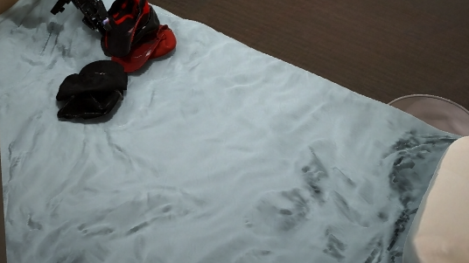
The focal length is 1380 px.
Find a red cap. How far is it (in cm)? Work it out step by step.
Location: (166, 40)
Edges: (122, 66), (173, 33)
Size in the image = sqrt((173 - 122)**2 + (66 - 33)**2) = 61 px
True size ~ 21.4 cm
Distance = focal length * true size / size in the image = 1380 * 21.4 / 61 = 484.1 cm
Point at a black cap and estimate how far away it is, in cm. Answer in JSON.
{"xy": [108, 72], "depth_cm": 457.7}
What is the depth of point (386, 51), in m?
6.082
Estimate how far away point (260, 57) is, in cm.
474.1
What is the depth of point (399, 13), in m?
6.293
